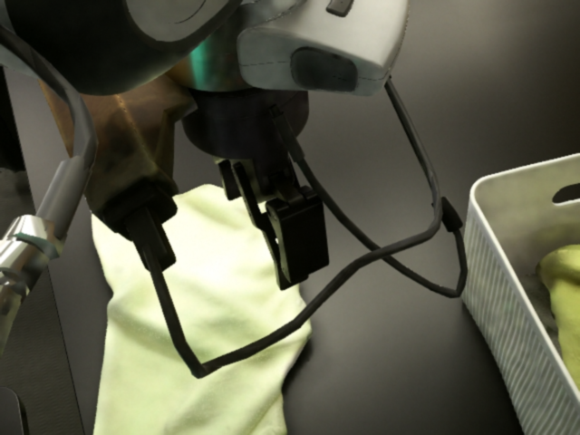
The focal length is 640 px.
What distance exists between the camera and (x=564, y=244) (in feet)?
2.14

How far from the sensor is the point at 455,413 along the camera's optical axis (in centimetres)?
59.5

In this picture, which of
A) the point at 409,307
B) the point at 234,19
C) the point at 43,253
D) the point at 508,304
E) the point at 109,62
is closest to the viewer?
the point at 43,253

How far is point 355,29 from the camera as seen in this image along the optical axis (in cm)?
29.3

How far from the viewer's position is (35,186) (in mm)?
806

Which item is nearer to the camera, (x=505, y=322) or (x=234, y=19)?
(x=234, y=19)

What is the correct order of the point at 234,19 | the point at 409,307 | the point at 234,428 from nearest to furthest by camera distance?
the point at 234,19, the point at 234,428, the point at 409,307

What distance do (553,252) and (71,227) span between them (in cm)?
53.1

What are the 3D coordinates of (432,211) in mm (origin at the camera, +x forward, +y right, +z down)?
(743, 165, -7)

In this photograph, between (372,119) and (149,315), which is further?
(372,119)

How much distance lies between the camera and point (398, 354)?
63.5 cm

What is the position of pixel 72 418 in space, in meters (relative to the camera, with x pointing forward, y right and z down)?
(1.343, -0.454, 0.420)

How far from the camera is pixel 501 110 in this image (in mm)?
839

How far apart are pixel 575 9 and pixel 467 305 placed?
56.8 centimetres

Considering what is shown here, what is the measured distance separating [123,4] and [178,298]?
50.0cm

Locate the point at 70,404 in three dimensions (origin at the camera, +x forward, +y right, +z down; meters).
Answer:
(1.362, -0.466, 0.397)

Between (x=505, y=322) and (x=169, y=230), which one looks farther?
(x=169, y=230)

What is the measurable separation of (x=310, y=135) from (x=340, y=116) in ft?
0.17

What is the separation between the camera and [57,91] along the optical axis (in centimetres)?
17.4

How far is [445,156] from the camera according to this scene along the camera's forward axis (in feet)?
2.61

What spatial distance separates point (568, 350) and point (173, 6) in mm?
506

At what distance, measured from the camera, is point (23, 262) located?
13.5cm

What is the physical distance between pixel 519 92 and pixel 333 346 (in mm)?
450
